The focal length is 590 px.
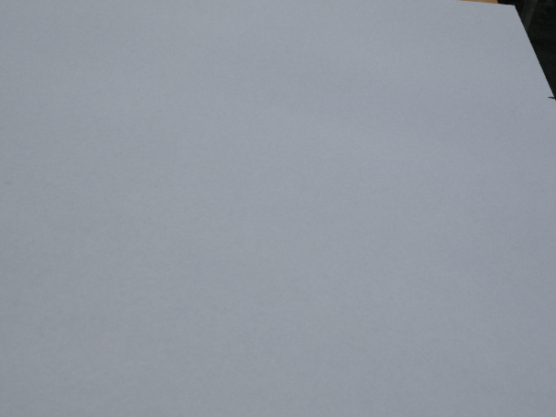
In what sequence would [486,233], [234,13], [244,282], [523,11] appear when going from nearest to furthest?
[244,282]
[486,233]
[234,13]
[523,11]

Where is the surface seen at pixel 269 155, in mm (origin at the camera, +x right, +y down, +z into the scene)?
(-4, -27, 296)

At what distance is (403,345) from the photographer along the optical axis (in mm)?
215

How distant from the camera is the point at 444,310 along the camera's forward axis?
0.748 feet

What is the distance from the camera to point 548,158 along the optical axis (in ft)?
1.001

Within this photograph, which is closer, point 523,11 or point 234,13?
point 234,13

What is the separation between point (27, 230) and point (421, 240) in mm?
169

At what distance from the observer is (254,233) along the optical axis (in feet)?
0.836

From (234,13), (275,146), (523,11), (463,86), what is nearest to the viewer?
(275,146)

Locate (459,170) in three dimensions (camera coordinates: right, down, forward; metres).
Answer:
(0.090, -0.019, 0.294)

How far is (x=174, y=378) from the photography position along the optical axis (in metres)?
0.201

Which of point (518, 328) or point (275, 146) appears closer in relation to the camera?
point (518, 328)

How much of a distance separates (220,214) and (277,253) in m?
0.034

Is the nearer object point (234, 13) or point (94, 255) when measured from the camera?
point (94, 255)

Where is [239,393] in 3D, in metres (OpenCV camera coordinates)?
(-0.013, 0.062, 0.198)

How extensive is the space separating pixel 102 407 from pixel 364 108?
0.213 meters

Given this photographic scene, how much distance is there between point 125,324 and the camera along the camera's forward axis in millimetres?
217

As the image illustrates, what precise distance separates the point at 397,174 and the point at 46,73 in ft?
0.693

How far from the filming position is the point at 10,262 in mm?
236

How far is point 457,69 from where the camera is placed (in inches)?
14.62

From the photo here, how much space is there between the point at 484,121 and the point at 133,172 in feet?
0.629

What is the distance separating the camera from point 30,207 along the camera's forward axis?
261mm
